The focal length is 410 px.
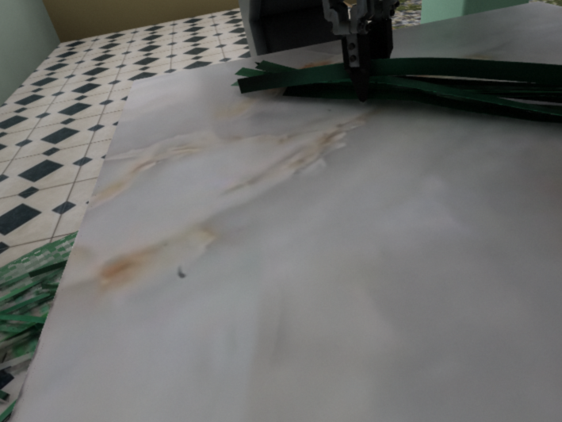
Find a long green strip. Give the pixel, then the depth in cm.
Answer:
(397,80), 37.7 cm

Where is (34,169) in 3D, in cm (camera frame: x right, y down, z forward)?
(-89.8, -15.0, 148.9)

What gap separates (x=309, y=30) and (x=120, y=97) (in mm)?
1404

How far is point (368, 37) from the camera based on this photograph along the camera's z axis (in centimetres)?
36.1

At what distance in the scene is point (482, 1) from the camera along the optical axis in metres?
1.241

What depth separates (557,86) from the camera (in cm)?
33.3

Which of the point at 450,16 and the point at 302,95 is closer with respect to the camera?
the point at 302,95

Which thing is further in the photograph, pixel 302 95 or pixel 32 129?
pixel 32 129

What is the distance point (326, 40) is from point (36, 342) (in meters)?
0.863

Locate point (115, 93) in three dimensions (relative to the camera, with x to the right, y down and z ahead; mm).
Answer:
(-824, -578, 2057)

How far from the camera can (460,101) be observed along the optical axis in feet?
1.185

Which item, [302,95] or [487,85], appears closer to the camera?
[487,85]

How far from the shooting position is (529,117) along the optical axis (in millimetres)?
332

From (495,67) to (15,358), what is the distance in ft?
2.990

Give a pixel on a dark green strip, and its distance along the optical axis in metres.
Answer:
(502,112), 0.342 metres

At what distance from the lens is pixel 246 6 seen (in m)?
0.873

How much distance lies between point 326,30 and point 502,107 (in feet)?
2.036

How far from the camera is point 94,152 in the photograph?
153.4cm

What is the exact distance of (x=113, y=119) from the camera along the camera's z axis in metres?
1.781
